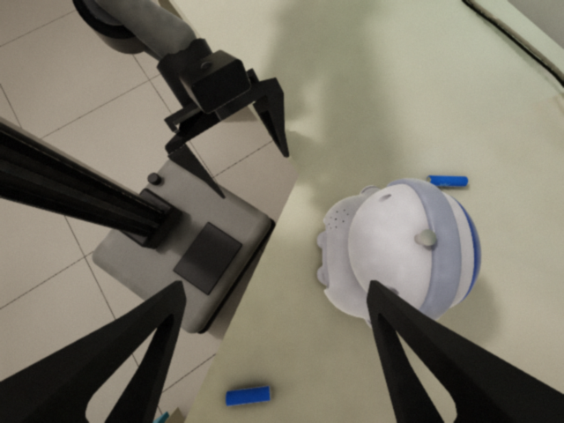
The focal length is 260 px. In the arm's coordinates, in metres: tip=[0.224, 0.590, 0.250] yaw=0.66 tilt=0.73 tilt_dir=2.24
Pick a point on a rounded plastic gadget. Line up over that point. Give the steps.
Rounded plastic gadget: at (434, 228)
Spot straight below the gripper: (281, 280)
Offset right in the picture ≈ 0.095 m
Offset up in the picture ≈ 0.035 m
Picture right, in the arm's axes = (cos(yaw), sin(yaw)) = (cos(0.66), sin(0.66)) = (0.790, 0.613)
Picture up, in the arm's axes = (-sin(yaw), cos(yaw)) = (-0.613, 0.790)
Move = offset right × picture right + offset up × picture up = 0.095 × (0.790, 0.613) + 0.035 × (-0.613, 0.790) = (0.054, 0.086) m
Target = tip + move = (0.224, 0.590) + (0.054, 0.086) = (0.278, 0.676) m
Length of the move = √(0.054² + 0.086²) = 0.102 m
Already lined up (within 0.02 m)? 0.102 ≥ 0.02, so no
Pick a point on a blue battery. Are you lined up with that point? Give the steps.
Blue battery: at (258, 397)
Spot straight below the gripper: (281, 280)
Offset right in the picture ≈ -0.024 m
Offset up in the picture ≈ -0.123 m
Picture right, in the arm's axes = (cos(yaw), sin(yaw)) = (cos(0.66), sin(0.66)) = (0.790, 0.613)
Picture up, in the arm's axes = (-sin(yaw), cos(yaw)) = (-0.613, 0.790)
Move = offset right × picture right + offset up × picture up = -0.024 × (0.790, 0.613) + (-0.123) × (-0.613, 0.790) = (0.056, -0.112) m
Target = tip + move = (0.224, 0.590) + (0.056, -0.112) = (0.280, 0.478) m
Length of the move = √(0.056² + (-0.112)²) = 0.125 m
Lined up (within 0.02 m)? 0.125 ≥ 0.02, so no
